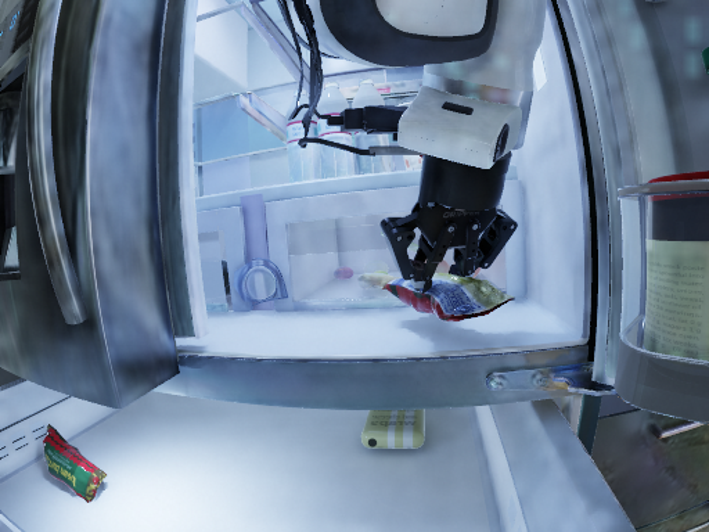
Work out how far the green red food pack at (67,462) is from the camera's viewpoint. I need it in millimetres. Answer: 344
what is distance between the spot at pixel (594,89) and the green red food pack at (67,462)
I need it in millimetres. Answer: 726
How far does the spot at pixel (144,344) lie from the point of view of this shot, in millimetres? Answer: 322
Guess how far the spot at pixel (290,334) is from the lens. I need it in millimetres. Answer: 436
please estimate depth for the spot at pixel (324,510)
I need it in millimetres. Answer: 363
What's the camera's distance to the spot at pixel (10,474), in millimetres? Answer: 324
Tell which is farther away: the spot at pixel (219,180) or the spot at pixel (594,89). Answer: spot at pixel (219,180)
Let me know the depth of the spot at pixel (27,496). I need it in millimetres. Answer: 293
